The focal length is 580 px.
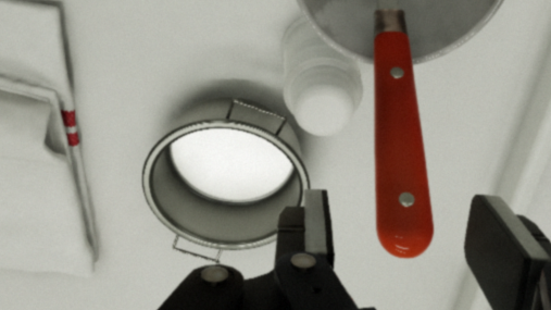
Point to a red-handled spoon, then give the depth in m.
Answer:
[404,206], 0.180 m

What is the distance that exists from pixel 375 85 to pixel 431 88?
0.142 m

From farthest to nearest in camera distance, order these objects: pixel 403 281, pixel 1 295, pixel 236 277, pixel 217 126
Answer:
1. pixel 1 295
2. pixel 403 281
3. pixel 217 126
4. pixel 236 277

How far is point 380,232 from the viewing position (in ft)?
0.590

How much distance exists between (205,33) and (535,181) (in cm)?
21.3

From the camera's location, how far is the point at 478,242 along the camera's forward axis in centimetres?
15.9

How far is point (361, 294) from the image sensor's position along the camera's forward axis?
45.0cm

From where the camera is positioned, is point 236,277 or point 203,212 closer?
point 236,277

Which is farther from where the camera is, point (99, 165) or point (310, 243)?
point (99, 165)

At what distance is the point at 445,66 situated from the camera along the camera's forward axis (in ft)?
1.080

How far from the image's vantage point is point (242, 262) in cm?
43.4

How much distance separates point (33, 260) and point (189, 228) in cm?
13.6

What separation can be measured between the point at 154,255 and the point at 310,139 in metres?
0.157

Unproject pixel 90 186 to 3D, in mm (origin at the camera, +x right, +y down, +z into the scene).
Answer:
(-126, 21, 397)

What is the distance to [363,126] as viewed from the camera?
0.356 m

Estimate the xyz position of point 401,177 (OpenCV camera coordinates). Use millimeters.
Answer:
(41, 7, 186)

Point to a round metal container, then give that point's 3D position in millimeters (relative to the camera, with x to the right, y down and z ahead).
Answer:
(201, 182), at (-49, 18, 386)

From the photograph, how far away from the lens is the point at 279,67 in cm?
33.4

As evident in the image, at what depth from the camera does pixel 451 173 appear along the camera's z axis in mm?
375
